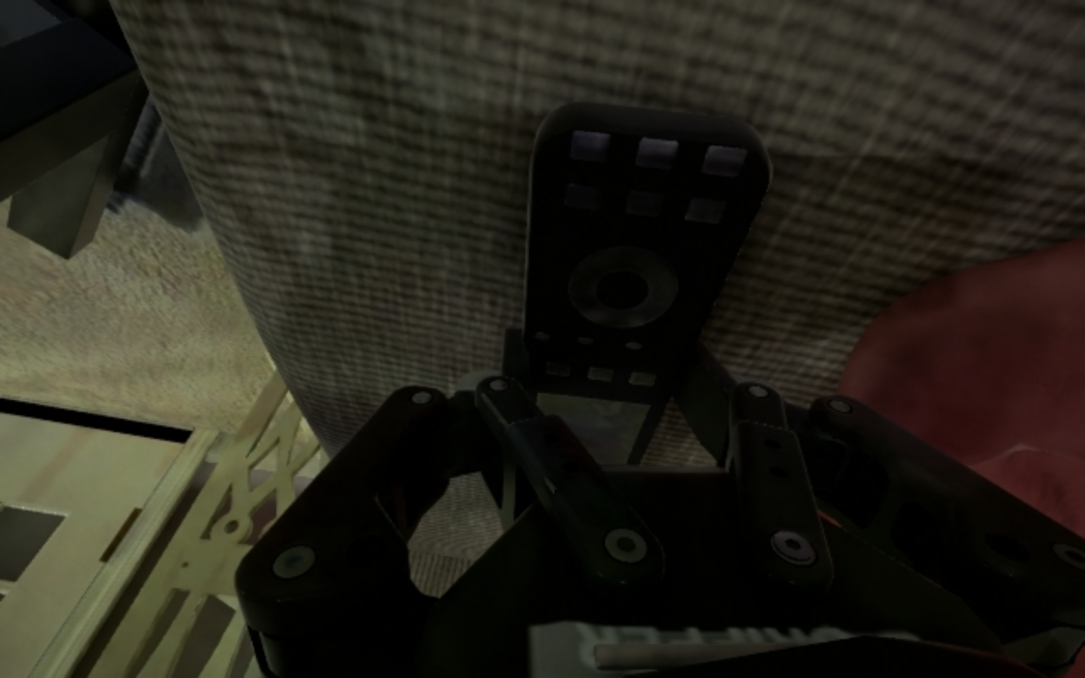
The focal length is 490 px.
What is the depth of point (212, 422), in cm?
115.2
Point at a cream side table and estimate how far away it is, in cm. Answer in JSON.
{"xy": [187, 560], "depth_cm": 57.4}
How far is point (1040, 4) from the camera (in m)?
0.095
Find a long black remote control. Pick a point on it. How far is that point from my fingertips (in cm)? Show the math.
Where the fingertips would meet: pixel (597, 351), depth ≈ 17.2 cm
Long black remote control: pixel (650, 244), depth ≈ 12.0 cm
Ahead = object depth - fingertip depth = 12.0 - 17.2 = -5.2 cm
Right of the fingertips ≈ 0.7 cm
Down from the fingertips ≈ -2.7 cm
Total distance = √(ahead² + right² + down²) = √((-5.2)² + 0.7² + (-2.7)²) = 5.9 cm
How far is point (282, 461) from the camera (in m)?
0.665
